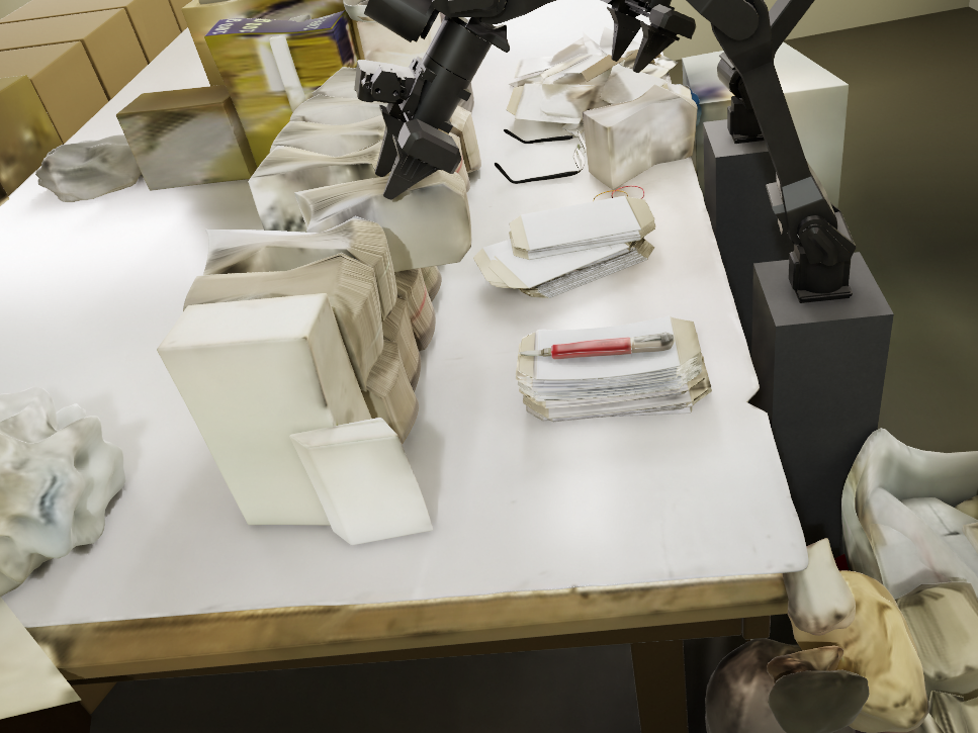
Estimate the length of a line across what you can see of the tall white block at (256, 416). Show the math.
Physical size ≈ 14.9 cm
Opposite edges: (202, 436), (356, 380)
Size in pixels = √((356 - 202)² + (436 - 380)²) = 164 px
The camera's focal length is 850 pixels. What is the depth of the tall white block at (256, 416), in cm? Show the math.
Depth = focal length · physical size / size in pixels = 850 · 14.9 / 164 = 77.2 cm
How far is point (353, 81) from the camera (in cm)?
127.0
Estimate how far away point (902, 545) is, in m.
1.12
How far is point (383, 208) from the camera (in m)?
0.98
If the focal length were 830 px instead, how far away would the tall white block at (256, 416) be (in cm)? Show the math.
Depth = focal length · physical size / size in pixels = 830 · 14.9 / 164 = 75.4 cm
